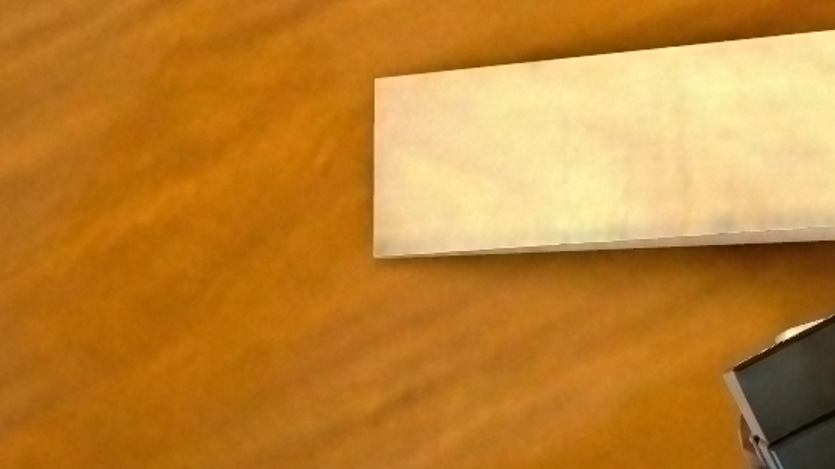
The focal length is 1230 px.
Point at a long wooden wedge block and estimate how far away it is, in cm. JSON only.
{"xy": [455, 185], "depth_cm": 19.2}
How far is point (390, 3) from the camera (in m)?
0.205
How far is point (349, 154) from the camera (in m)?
0.199
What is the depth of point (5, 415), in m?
0.193
